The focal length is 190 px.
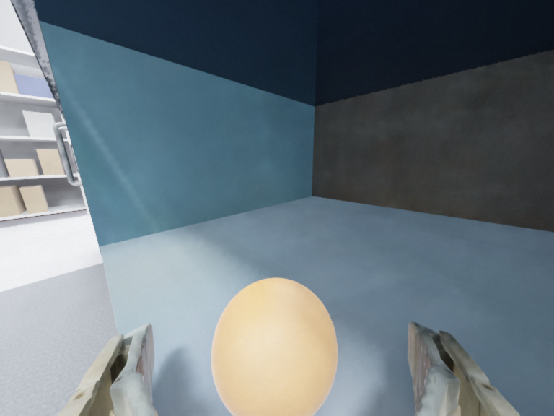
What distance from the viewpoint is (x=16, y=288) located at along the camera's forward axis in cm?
104.2

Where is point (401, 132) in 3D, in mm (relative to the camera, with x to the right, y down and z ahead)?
(310, -188, 470)

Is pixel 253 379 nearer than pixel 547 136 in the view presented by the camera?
Yes

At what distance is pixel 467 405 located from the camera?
0.07 m

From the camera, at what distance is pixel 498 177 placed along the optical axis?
0.37 metres

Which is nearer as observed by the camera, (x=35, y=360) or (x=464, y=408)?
(x=464, y=408)

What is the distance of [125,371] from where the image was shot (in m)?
0.07

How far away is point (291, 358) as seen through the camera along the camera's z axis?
0.254 feet

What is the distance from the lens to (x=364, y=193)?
0.56 m

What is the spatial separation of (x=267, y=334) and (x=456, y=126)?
549 mm

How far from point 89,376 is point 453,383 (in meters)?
0.12

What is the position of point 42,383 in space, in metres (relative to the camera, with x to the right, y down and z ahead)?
(-0.740, 0.551, 0.594)

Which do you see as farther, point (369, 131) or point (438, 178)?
point (369, 131)

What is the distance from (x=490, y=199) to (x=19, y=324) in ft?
5.51

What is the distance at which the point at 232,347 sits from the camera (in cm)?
8.3

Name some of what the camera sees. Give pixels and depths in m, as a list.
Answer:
- orange ball (284, 323): 0.085 m
- cabinet door (68, 172): 0.524 m

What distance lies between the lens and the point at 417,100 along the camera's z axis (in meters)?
0.44

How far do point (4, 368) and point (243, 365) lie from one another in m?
1.17
